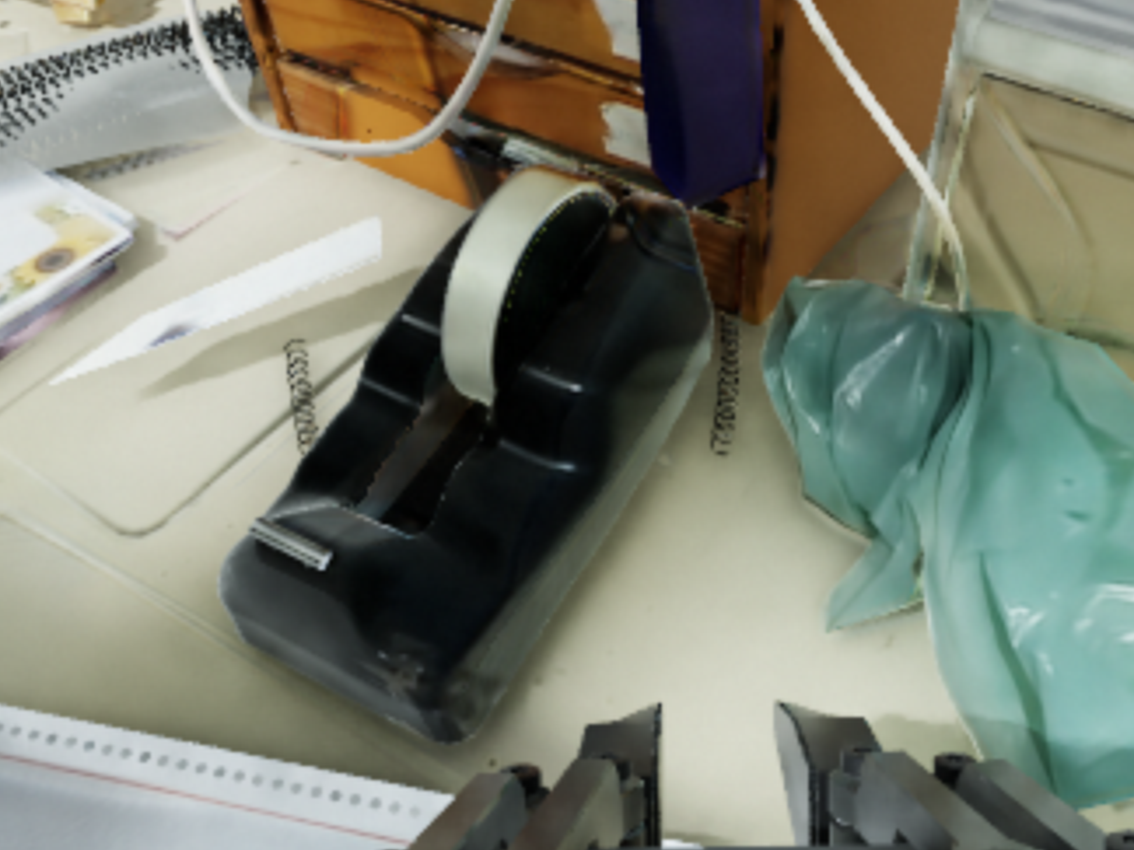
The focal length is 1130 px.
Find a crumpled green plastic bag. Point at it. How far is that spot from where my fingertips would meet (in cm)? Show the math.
Where the fingertips would meet: at (718, 716), depth: about 23.2 cm
Crumpled green plastic bag: at (1111, 561), depth: about 30.6 cm
Forward = object depth - fingertip depth = 30.6 - 23.2 = 7.4 cm
Right of the fingertips: about 10.9 cm
Down from the fingertips: about -2.4 cm
Straight-line distance = sqrt(forward^2 + right^2 + down^2) = sqrt(7.4^2 + 10.9^2 + (-2.4)^2) = 13.4 cm
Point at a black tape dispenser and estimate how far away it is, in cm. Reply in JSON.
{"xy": [383, 585], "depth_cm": 31.7}
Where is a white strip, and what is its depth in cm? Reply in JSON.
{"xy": [334, 257], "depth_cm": 43.7}
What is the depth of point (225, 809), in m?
0.322
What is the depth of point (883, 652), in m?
0.375
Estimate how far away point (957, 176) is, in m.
0.403
